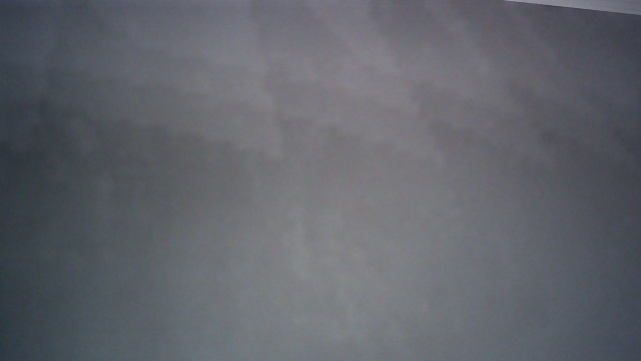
how far away is point <341, 235> from the camera in this shot
(1) 0.23m (2) 0.84m (3) 0.44m
2
Say which is nearer to the lens: point <184, 213> or point <365, 104>.
(1) point <365, 104> (2) point <184, 213>
2
I want to know how far point <591, 110> is from the camera.
(1) 0.55m (2) 0.27m (3) 1.10m (4) 2.19m
3
Compute the depth of point <83, 170> in camera coordinates.
(1) 1.62m (2) 0.82m (3) 3.23m (4) 6.41m
2
Determine whether point <482, 70> is positioned farther from the camera than point <295, 329>.
(1) No (2) Yes
2
